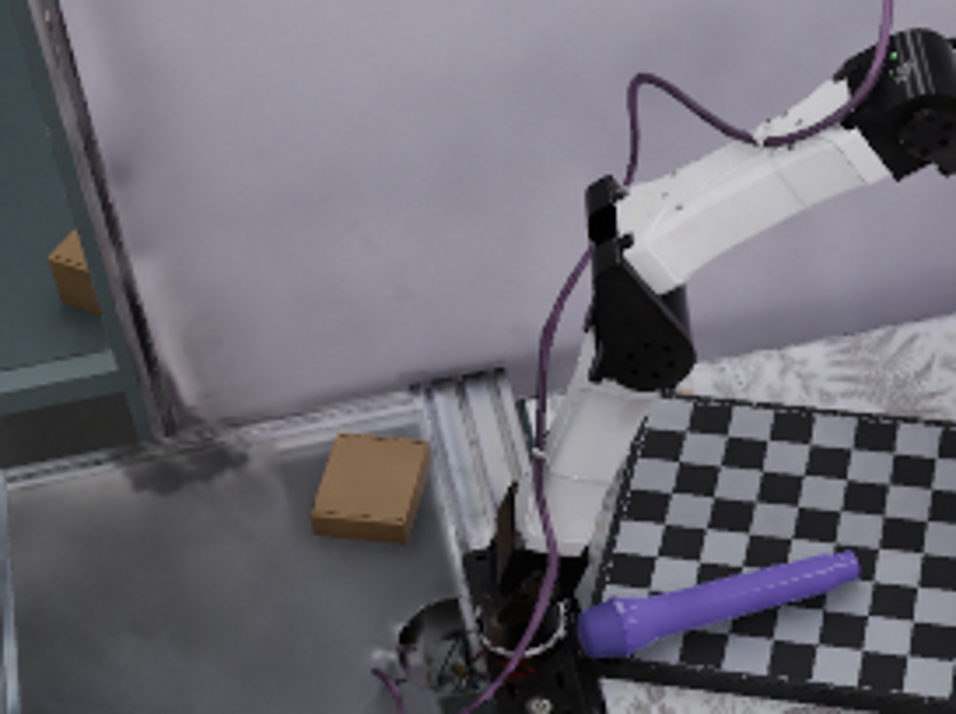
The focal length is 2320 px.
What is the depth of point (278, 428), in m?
2.126
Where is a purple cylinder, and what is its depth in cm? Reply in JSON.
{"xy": [695, 607], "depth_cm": 185.7}
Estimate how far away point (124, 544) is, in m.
2.035
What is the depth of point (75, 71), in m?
1.822
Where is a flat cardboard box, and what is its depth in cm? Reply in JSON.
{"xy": [372, 474], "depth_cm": 202.3}
